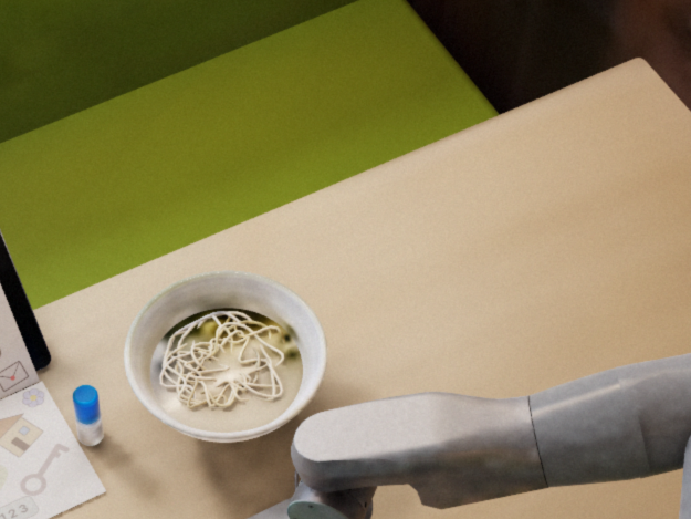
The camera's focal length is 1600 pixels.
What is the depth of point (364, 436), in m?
1.237
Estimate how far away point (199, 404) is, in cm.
162.8
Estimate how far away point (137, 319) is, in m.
1.646
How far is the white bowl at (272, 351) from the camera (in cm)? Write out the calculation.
Real size ≈ 20.6 cm
Edge pixels: (139, 312), (312, 398)
Size in pixels = sqrt((312 - 139)^2 + (398 - 312)^2) = 193 px
Distance from the camera = focal length * real size / size in pixels = 1600 * 20.6 / 193 = 170.8 cm
